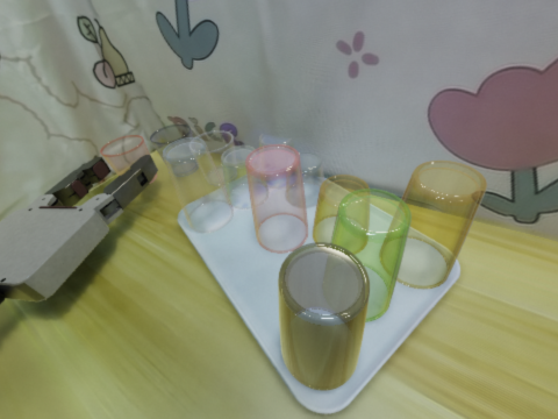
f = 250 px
Between the clear cup at pixel (212, 204) and the pink cup at pixel (278, 190), the nearer to the camera turns out to be the pink cup.
Of pixel (477, 306) and the smoky grey cup at pixel (323, 311), the one nearer the lens is the smoky grey cup at pixel (323, 311).
The distance of the smoky grey cup at pixel (323, 311) from pixel (465, 413) is about 19.2 centimeters.
Pixel (90, 183) lies at roughly 47.8 centimeters from the camera.
